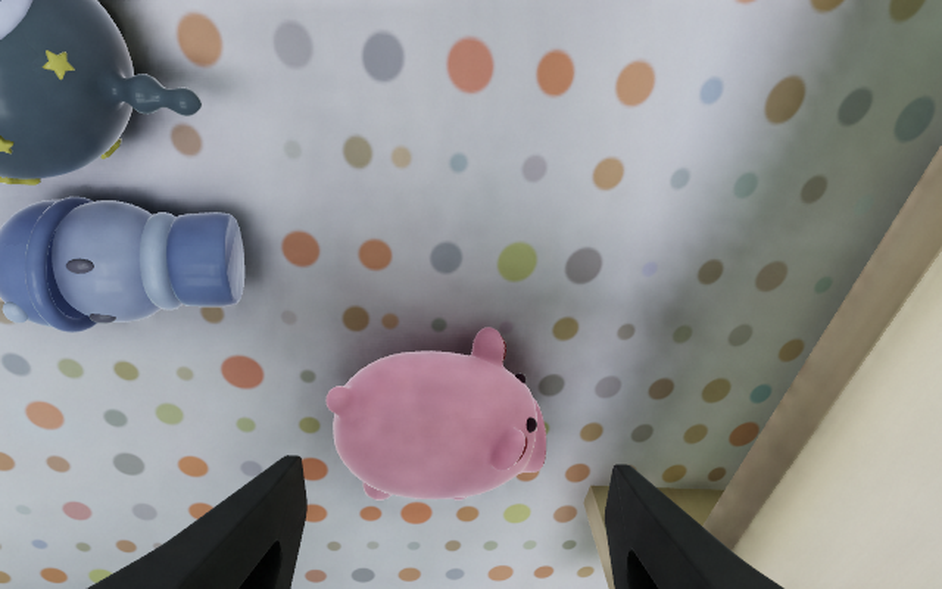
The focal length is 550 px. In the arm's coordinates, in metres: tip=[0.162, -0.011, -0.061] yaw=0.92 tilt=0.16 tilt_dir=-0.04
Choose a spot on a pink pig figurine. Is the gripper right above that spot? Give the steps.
Pink pig figurine: pixel (414, 414)
Spot straight below the gripper: (455, 462)
Offset right in the image ≈ -0.008 m
Offset up in the image ≈ 0.010 m
Image right, in the arm's axes = (cos(yaw), sin(yaw)) = (cos(0.92), sin(0.92)) = (0.606, 0.796)
Image up, in the arm's axes = (-sin(yaw), cos(yaw)) = (-0.796, 0.606)
Move = offset right × image right + offset up × image up = -0.008 × (0.606, 0.796) + 0.010 × (-0.796, 0.606) = (-0.013, 0.000) m
Goal = tip + move = (0.162, -0.011) + (-0.013, 0.000) = (0.149, -0.011) m
Length of the move = √((-0.013)² + 0.000²) = 0.013 m
Lined up (within 0.02 m)? 0.013 < 0.02, so yes
